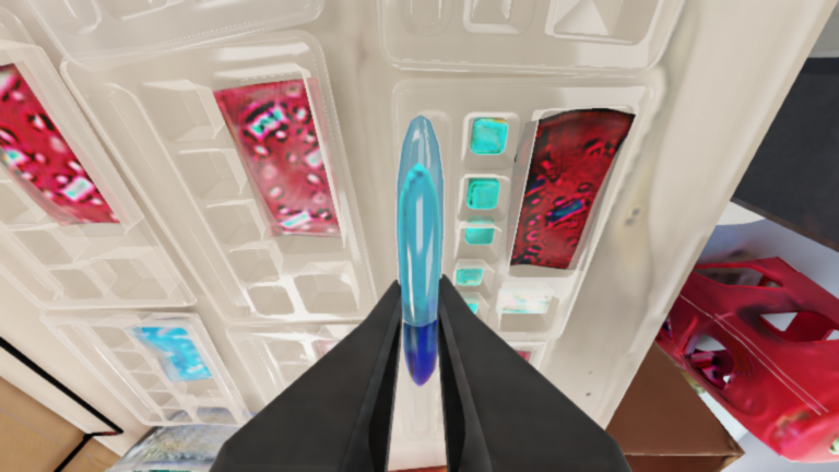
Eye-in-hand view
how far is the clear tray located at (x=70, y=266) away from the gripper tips 0.205 m
